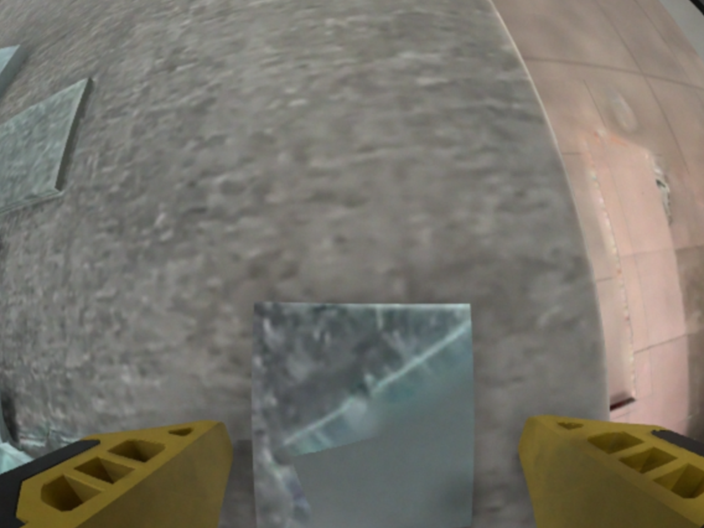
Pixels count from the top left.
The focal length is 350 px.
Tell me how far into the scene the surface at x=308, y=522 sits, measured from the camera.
8.5 centimeters.
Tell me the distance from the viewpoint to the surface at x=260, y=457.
9.0 centimeters.
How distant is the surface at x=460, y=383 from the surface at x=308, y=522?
6.2 centimeters.
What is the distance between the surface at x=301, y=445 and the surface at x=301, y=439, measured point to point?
0.2 centimeters.
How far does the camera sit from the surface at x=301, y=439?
9.1 centimeters.
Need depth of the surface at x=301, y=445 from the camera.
9.0 centimeters.
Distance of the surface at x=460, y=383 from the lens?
9.2 centimeters.
